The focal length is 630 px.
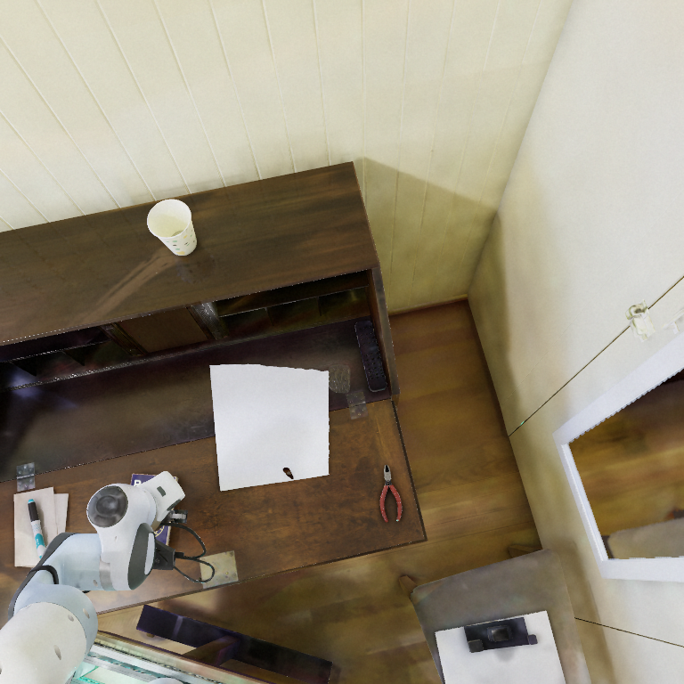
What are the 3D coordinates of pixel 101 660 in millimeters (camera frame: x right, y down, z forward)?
(-524, 695, 1382)

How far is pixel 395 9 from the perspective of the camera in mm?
1111

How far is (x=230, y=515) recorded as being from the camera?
1.456m

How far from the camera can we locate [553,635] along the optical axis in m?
1.638

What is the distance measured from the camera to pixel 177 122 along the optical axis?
1.257 meters

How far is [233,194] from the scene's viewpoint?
143.4 cm

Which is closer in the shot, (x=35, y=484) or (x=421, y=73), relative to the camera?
(x=421, y=73)

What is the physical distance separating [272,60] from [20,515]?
1143mm

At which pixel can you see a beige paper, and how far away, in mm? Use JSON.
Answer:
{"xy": [53, 525], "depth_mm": 1453}

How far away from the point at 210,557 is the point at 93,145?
916 mm

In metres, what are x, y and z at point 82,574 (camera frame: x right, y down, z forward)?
(-0.436, 0.391, 1.064)

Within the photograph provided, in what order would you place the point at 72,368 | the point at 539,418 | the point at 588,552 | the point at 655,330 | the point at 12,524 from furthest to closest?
the point at 539,418 > the point at 588,552 > the point at 72,368 > the point at 12,524 > the point at 655,330

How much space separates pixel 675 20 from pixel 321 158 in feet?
2.521

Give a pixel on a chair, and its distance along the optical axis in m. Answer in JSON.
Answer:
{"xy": [448, 598], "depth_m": 1.678}

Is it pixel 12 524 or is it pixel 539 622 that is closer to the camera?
pixel 12 524

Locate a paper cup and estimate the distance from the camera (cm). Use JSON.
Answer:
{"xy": [175, 215], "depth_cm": 135.5}

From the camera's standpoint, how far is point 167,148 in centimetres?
132.4

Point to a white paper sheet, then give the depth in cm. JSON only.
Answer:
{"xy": [251, 435], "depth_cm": 150.6}

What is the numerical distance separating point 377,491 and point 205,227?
28.12 inches

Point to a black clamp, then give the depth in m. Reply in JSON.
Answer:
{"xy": [496, 637], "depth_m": 1.620}

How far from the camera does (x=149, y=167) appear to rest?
136.8cm

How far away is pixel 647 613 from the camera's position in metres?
1.418
